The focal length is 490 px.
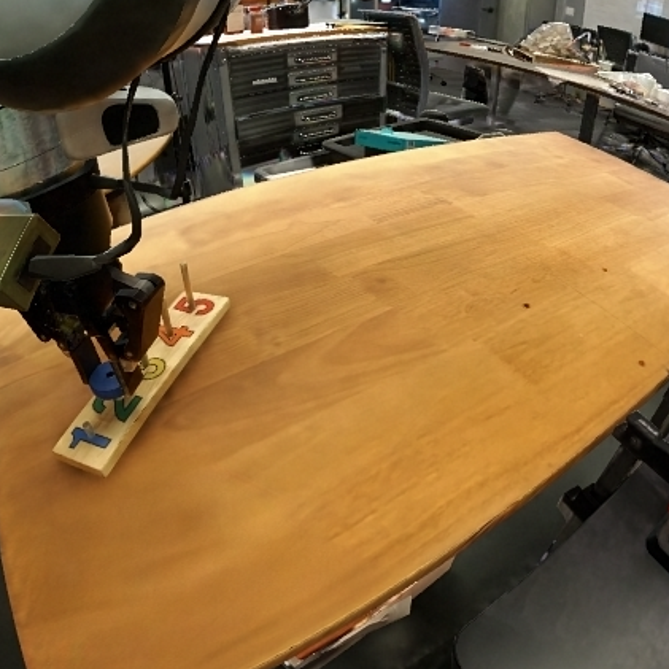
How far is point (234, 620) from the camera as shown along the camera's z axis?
246 mm

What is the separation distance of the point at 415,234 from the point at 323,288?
162 millimetres

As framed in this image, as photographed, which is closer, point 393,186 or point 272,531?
point 272,531

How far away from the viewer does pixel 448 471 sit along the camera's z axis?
32.7 centimetres

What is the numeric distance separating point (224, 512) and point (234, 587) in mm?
55

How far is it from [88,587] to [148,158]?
0.67 meters

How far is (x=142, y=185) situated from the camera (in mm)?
221

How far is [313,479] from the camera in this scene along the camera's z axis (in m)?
0.33

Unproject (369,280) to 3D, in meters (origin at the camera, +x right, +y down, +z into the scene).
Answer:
(0.036, -0.057, 0.513)

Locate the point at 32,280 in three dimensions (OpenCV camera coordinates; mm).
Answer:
(-125, -26, 179)

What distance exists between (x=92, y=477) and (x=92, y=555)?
0.07 meters

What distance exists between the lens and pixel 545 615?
0.24 metres

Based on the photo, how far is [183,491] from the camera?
0.32m

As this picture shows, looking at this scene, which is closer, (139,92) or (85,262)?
(85,262)

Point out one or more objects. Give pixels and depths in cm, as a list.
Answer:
- pot (278, 21): 160.4 cm

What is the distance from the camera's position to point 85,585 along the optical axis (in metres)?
0.26

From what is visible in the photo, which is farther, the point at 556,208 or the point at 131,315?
the point at 556,208

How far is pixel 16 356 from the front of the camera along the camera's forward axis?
437 millimetres
